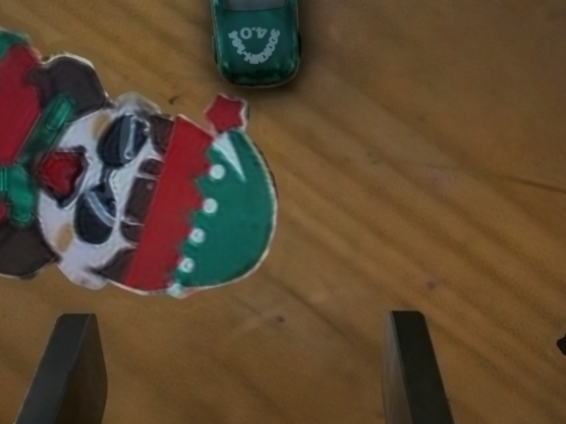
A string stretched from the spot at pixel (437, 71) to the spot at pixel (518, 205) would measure five centimetres.
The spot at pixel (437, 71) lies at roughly twenty-three centimetres from the camera.
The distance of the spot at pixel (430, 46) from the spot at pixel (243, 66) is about six centimetres.
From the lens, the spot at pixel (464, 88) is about twenty-three centimetres away.
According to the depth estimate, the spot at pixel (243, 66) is twenty-two centimetres from the camera.
